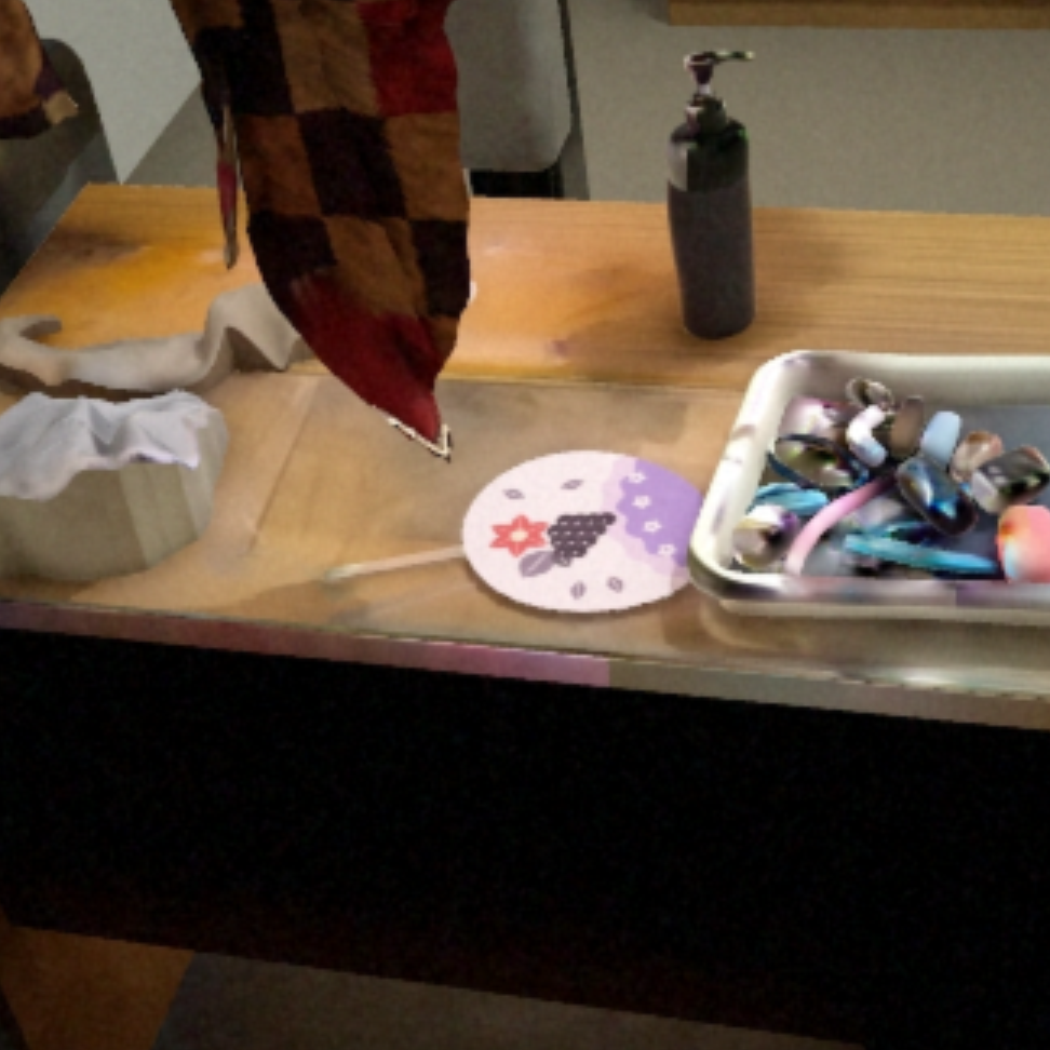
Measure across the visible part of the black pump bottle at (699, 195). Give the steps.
Real size: about 6.3 cm
Endpoints: (667, 197), (751, 194)
Size in the image = sqrt((751 - 667)^2 + (197 - 194)^2) = 84 px
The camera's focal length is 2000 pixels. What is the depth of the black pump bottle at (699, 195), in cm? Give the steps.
Distance from the camera = focal length * real size / size in the image = 2000 * 6.3 / 84 = 150.0 cm
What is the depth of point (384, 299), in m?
1.272
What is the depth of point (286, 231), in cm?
124.6
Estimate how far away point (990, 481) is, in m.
1.303
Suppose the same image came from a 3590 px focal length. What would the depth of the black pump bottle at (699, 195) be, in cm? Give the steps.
Distance from the camera = focal length * real size / size in the image = 3590 * 6.3 / 84 = 269.2 cm
